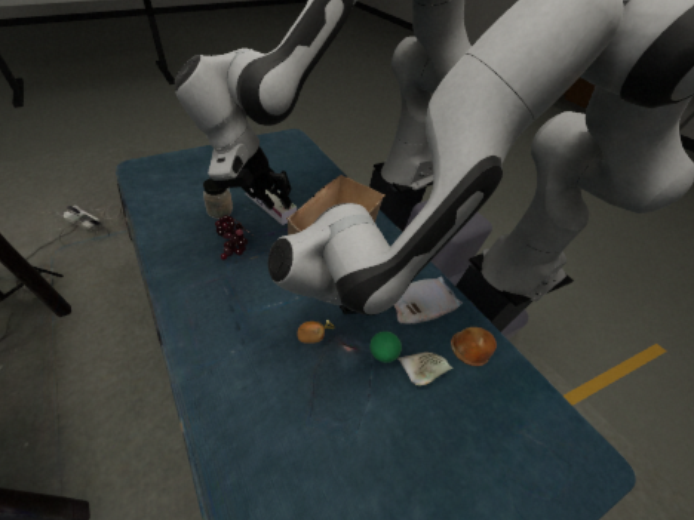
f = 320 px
Query: distance from the white packet located at (x=426, y=363) to the surface at (x=337, y=215)?
Result: 394 millimeters.
Query: does the surface at (x=107, y=255) sit closer to the lens than the white packet located at (x=426, y=363) does
Result: No.
Query: How far off is the red grapes located at (x=221, y=224) from whoever took this picture?
Result: 874 millimeters.
Query: What's the distance from my viewpoint to the surface at (x=536, y=222)?
Result: 778 millimeters.
Query: Which is closer: the surface at (x=138, y=311), the surface at (x=337, y=215)?
Result: The surface at (x=337, y=215).
Query: am i right that the surface at (x=648, y=368) is further from camera than the surface at (x=257, y=98)
Result: Yes.
